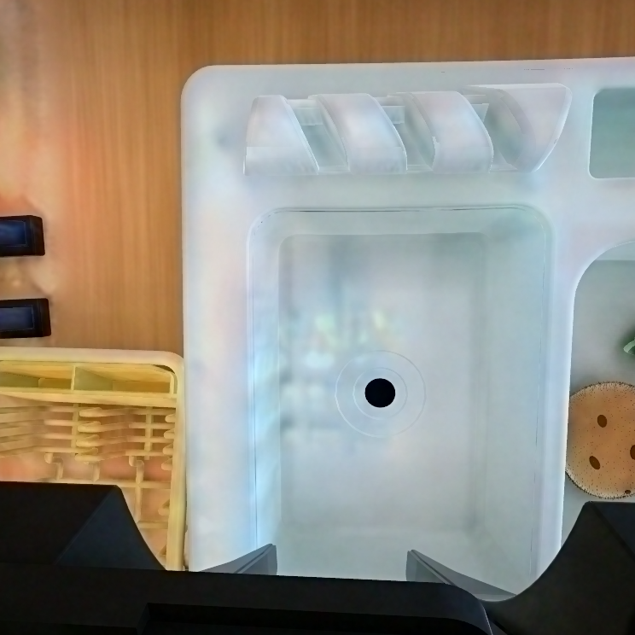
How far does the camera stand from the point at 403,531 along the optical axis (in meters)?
0.231

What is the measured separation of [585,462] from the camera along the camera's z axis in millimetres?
201

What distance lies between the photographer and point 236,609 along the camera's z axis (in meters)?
0.034

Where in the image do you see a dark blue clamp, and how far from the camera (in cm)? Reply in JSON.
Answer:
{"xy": [35, 321], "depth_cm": 25.5}

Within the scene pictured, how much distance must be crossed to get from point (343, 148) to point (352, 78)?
0.033 m

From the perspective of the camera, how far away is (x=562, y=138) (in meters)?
0.160

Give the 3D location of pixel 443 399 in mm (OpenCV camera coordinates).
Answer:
(69, 45, 225)

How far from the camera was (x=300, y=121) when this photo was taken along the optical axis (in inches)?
6.37

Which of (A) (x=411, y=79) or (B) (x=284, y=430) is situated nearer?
(A) (x=411, y=79)

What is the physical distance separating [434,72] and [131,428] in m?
0.252

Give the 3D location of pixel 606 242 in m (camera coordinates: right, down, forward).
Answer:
(0.113, -0.029, 0.162)

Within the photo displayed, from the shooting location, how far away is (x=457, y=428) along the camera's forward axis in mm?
225

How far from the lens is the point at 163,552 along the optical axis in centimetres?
21.4

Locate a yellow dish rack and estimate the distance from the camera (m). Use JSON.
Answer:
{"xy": [35, 381], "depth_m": 0.263}

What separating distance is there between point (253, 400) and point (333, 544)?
103mm

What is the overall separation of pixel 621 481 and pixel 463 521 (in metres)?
0.080

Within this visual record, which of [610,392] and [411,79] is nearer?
[411,79]

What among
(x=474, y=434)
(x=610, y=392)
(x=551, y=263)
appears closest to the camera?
(x=551, y=263)

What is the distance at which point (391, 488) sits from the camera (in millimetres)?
230
